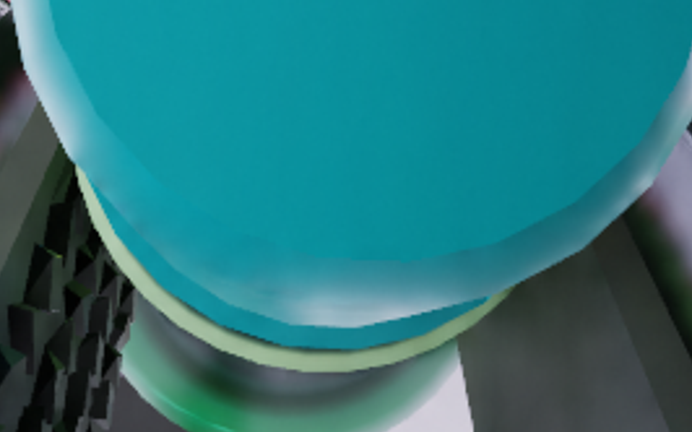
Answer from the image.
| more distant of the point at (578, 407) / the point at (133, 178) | The point at (578, 407) |
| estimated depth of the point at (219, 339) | 0.052 m |
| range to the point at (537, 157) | 0.028 m |
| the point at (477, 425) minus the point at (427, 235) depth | 0.055 m |
